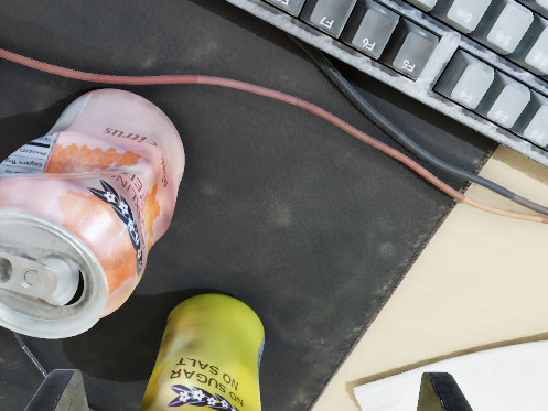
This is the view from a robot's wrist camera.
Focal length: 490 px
how far away is the spot at pixel (74, 152) from the camera in this shot
In centimetres, please. A rough figure will do.

The spot at pixel (74, 152) sits about 20 centimeters away.

I'm trying to figure out how much farther back the red cable at (433, 180) is than the pink can at (56, 216). Any idea? In centimetres, please. A rough figure will do.

By about 11 centimeters.

At what distance from the camera does the spot at pixel (455, 111) appear? In centimetres, please. A rough figure will do.

About 23 centimeters from the camera.

